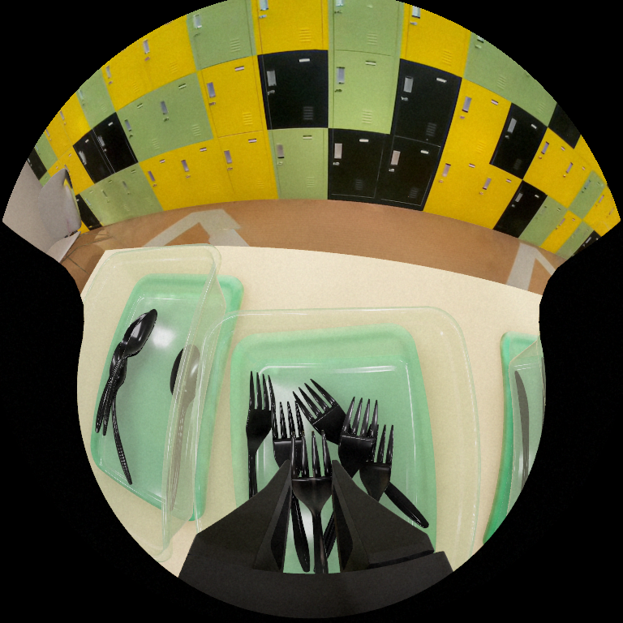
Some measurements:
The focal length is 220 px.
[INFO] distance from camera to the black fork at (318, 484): 9.6 cm.
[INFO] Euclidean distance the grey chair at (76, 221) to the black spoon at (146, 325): 161.9 cm.
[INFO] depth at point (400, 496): 10.6 cm.
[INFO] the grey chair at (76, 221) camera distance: 77.7 cm.
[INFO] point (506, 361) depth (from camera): 15.7 cm.
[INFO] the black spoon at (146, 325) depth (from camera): 17.6 cm.
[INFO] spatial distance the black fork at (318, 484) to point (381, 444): 5.1 cm.
